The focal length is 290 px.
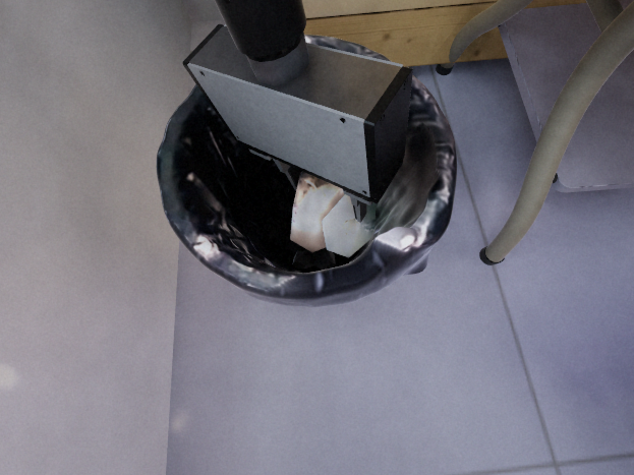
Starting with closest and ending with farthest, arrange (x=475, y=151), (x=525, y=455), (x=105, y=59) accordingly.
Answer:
(x=105, y=59) → (x=525, y=455) → (x=475, y=151)

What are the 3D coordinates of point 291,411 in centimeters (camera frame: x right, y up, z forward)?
(-3.6, -24.5, 40.7)

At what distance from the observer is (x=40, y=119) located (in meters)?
0.260

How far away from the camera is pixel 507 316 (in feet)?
1.403

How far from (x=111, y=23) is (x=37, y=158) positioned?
23.6 cm

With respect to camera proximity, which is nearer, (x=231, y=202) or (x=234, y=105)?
(x=234, y=105)

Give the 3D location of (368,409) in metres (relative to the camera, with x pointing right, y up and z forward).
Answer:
(0.073, -0.240, 0.403)

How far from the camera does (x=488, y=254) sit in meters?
0.433

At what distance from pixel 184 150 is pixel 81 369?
0.772 ft

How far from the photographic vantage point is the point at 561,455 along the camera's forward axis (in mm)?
376

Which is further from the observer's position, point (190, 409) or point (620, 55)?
point (190, 409)

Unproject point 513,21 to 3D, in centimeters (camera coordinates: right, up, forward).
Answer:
(28.2, 31.0, 40.9)

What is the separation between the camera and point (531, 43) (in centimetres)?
39.6

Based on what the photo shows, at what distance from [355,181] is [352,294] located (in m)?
0.081

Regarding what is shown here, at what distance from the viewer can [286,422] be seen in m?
0.403

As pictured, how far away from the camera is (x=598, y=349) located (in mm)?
409

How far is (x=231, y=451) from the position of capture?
39.7 cm

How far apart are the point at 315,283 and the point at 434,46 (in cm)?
51.8

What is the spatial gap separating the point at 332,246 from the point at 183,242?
0.580ft

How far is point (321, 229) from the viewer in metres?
0.347

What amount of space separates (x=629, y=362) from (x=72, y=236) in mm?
710

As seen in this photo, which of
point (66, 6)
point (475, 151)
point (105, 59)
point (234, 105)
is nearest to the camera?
point (234, 105)

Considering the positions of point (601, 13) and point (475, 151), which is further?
point (475, 151)
